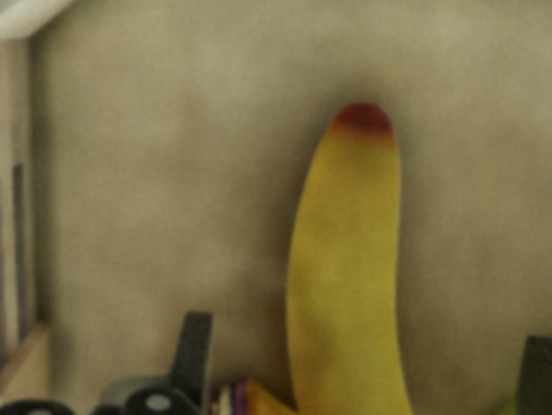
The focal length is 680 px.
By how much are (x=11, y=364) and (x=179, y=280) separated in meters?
0.06

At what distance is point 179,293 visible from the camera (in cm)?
24.1

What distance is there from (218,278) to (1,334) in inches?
2.88

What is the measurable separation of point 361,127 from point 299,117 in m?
0.03

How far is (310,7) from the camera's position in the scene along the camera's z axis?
215mm

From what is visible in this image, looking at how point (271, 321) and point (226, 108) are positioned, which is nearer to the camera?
point (226, 108)

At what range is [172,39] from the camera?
21.6 cm

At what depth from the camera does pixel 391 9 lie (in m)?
0.22

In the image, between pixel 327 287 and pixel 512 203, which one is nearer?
pixel 327 287

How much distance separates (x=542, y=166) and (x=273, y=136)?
0.09 meters

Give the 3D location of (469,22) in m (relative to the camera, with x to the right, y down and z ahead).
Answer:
(0.062, -0.059, 0.218)

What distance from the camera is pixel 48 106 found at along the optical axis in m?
0.22

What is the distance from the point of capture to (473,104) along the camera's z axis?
0.23 metres

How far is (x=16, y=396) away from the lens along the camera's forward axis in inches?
8.24

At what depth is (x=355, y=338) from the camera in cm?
20.8

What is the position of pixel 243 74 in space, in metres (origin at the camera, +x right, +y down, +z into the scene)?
(-0.011, -0.044, 0.220)

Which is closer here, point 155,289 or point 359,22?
point 359,22
